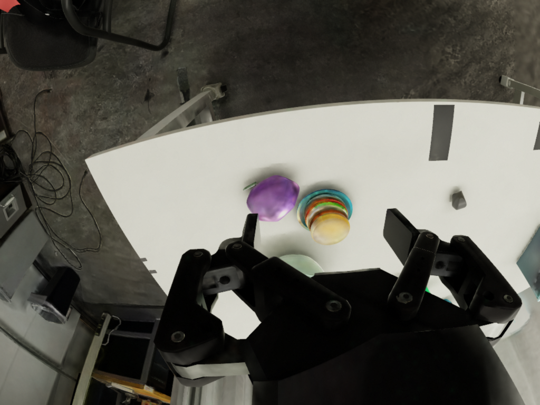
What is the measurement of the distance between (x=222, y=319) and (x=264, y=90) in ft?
3.049

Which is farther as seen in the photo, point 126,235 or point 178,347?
point 126,235

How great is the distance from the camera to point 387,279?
3.61 inches

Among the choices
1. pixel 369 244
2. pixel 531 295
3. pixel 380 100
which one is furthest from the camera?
pixel 531 295

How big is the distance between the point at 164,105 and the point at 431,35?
1347 mm

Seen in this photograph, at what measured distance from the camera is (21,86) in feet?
2.852

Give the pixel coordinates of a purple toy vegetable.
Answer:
[280, 191]

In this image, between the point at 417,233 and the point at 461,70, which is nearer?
the point at 417,233

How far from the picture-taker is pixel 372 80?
100.6 centimetres

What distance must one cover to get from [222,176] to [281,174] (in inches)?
3.82

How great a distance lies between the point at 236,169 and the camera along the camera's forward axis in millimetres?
395

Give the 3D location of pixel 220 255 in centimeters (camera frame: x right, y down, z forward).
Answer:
(-2.4, 2.6, 11.9)

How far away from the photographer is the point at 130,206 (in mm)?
434

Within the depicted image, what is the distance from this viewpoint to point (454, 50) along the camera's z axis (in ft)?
2.847

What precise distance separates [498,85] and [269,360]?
177.6cm

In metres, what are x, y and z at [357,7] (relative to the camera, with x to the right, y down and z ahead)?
(0.380, -0.847, 0.808)

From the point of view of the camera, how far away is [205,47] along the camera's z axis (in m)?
0.918

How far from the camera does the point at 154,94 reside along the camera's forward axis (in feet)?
3.364
